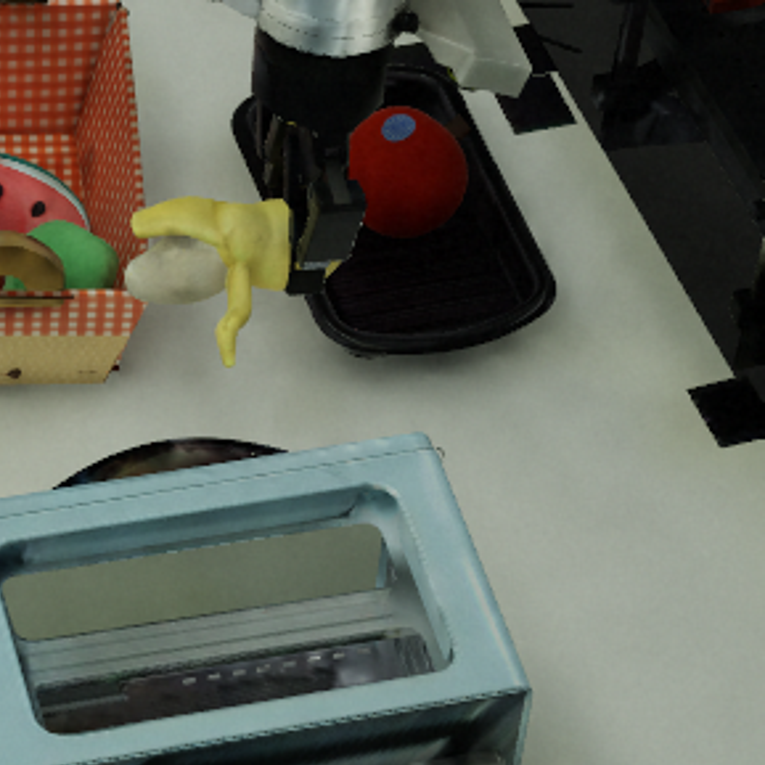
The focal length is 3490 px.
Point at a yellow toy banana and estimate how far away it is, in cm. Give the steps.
Location: (234, 258)
Endpoints: (124, 279), (285, 284)
Apparent size = √((285 - 124)² + (284 - 279)²) = 161 px
Actual size ≈ 9.2 cm
Distance = focal length × actual size / apparent size = 3490 × 9.2 / 161 = 199.4 cm
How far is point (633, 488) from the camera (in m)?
2.078
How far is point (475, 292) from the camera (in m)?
2.180
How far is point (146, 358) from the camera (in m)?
2.140
